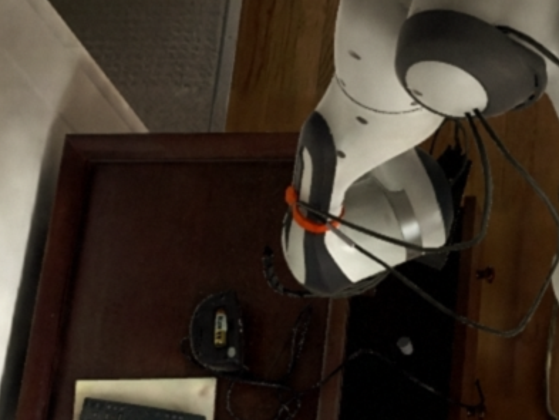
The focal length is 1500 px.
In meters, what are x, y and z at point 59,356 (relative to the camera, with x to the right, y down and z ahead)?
(-0.292, 0.194, 2.002)

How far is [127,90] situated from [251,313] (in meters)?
1.07

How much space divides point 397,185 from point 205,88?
1.39 meters

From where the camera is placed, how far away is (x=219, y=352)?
1896 mm

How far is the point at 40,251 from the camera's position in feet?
6.90

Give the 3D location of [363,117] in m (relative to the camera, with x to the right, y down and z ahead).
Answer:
(0.075, -0.083, 1.349)

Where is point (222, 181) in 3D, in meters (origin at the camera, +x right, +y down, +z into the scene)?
(-0.077, -0.038, 2.040)

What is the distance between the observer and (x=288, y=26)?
2.89 metres

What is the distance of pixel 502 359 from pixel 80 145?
0.86m

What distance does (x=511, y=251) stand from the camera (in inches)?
102.34

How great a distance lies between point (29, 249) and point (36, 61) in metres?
0.26

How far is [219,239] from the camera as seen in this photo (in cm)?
200.7

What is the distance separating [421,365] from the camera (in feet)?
6.54

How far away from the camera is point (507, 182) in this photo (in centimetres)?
265.0

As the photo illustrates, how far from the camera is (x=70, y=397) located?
6.476ft

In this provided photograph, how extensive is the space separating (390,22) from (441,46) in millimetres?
114

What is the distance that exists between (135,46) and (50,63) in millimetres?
842

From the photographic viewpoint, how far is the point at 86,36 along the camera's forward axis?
118.16 inches
